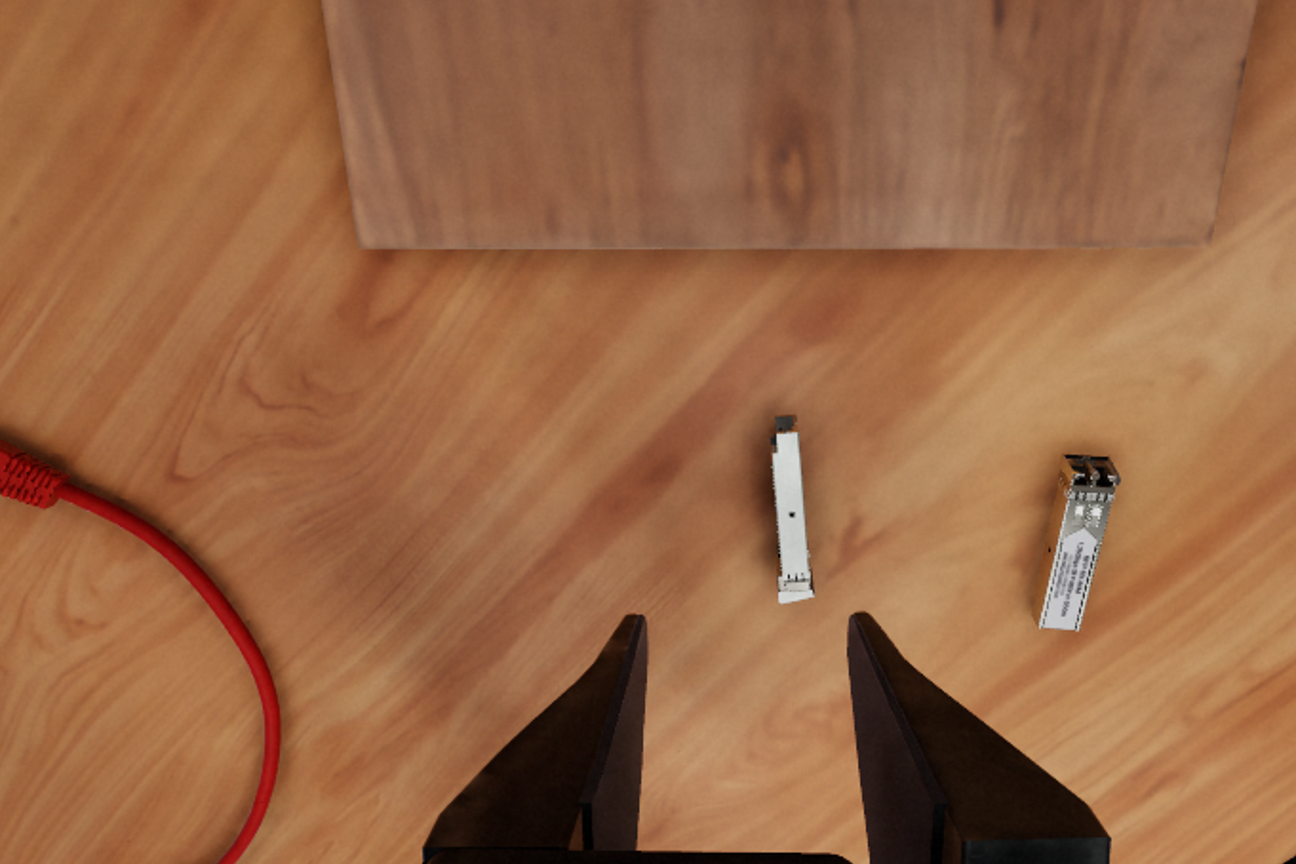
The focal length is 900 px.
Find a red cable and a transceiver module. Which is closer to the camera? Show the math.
Red cable: pixel (273, 727), depth ≈ 30.5 cm
Transceiver module: pixel (1068, 575), depth ≈ 27.1 cm
Depths: 27.1 < 30.5
Closer to the camera: transceiver module
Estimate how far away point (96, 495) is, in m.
0.28
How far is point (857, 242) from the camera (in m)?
0.23
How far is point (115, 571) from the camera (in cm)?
29.3
